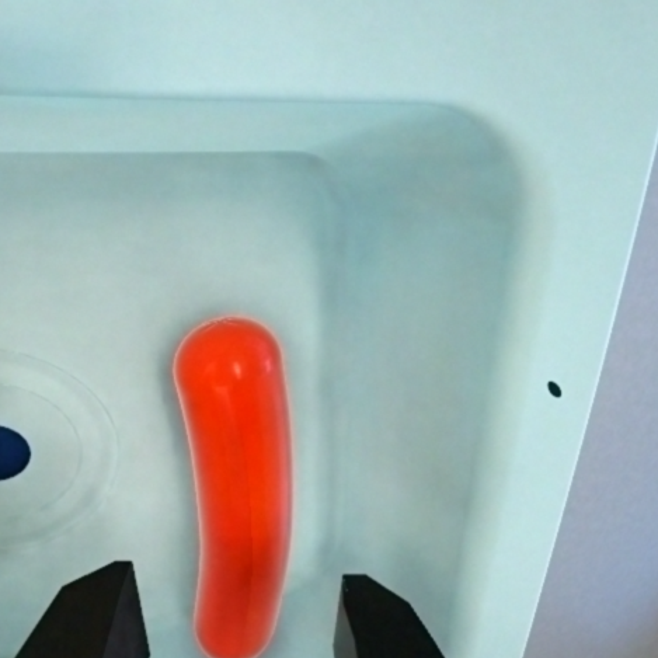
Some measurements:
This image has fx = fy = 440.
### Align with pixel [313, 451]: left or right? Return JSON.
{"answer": "right"}

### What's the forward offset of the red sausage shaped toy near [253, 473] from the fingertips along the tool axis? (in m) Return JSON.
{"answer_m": 0.023}

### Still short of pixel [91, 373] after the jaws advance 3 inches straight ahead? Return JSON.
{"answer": false}

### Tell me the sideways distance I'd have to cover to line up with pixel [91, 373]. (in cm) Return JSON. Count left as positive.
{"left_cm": 4.1}

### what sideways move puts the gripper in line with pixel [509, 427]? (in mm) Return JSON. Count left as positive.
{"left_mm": -53}

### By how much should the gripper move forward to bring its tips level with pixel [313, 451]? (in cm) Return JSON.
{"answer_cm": 5.7}

